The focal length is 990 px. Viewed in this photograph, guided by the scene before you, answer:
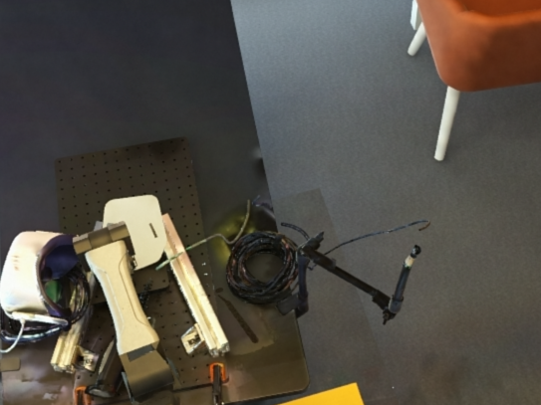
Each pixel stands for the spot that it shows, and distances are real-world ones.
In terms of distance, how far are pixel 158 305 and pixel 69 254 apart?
0.210 m

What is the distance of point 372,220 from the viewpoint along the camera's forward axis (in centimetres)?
298.0

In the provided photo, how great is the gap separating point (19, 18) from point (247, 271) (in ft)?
3.148

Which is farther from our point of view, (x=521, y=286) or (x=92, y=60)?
(x=521, y=286)

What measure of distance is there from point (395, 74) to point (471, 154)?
0.400 m

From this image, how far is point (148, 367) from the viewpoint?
4.992 feet

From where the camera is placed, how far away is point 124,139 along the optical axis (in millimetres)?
2278

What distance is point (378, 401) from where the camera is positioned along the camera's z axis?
2.673 meters

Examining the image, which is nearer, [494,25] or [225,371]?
[225,371]

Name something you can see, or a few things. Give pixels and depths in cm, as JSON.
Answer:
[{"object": "vr headset", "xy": [26, 299], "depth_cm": 189.6}, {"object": "black cable coil", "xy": [285, 244], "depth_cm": 206.5}]

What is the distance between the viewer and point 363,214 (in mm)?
2993

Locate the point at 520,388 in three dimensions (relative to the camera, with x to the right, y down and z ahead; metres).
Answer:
(0.680, 0.506, 2.673)

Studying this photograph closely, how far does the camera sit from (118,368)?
191.8 centimetres

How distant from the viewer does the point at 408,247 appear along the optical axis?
2.924 m

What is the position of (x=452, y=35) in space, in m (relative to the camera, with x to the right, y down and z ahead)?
(0.466, -0.428, 2.517)

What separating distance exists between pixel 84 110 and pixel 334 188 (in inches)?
38.41

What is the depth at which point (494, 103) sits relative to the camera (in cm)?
319.3

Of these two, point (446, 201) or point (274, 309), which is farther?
point (446, 201)
